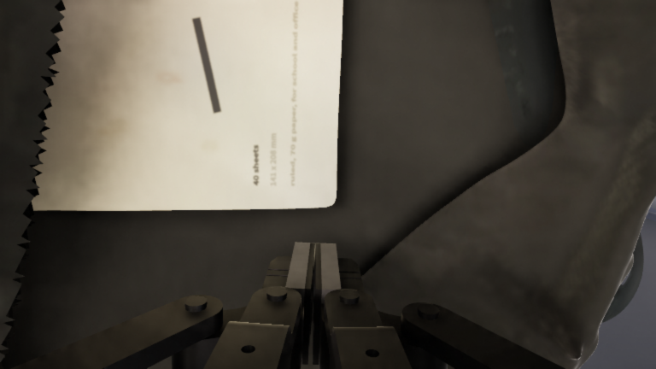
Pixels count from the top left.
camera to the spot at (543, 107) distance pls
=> 19.5 cm
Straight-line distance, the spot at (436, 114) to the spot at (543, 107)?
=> 4.7 cm
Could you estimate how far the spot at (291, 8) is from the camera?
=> 15.9 cm
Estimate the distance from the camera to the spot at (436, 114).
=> 18.6 cm
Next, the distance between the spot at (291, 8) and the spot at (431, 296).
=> 11.8 cm
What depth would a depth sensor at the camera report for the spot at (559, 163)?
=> 18.0 cm
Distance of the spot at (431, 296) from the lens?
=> 18.6 cm
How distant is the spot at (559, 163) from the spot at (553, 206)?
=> 1.6 cm
